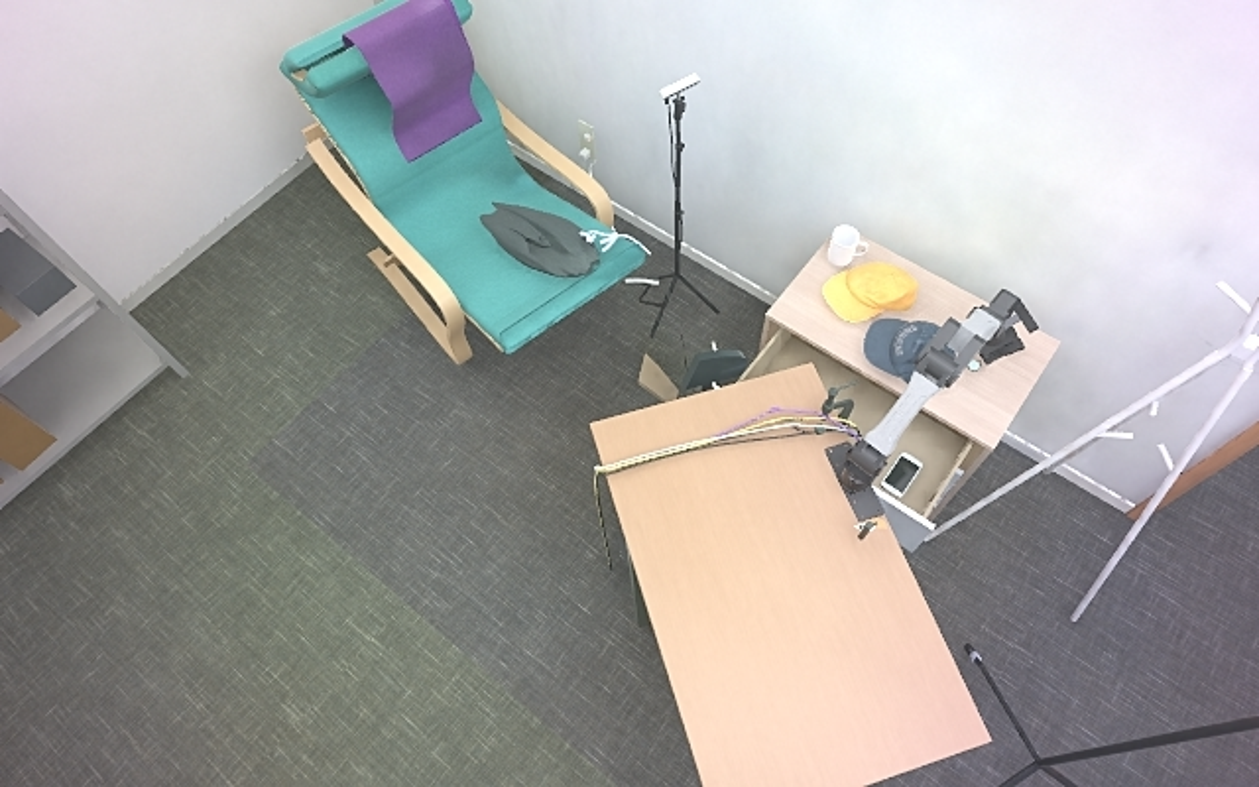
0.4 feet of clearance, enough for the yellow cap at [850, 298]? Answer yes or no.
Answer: No.
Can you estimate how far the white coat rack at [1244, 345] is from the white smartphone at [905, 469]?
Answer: distance from the white smartphone at [905, 469] to the white coat rack at [1244, 345] is roughly 3 feet
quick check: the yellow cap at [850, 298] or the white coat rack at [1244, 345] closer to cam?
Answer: Looking at the yellow cap at [850, 298] and the white coat rack at [1244, 345], what sits nearer the lens is the white coat rack.
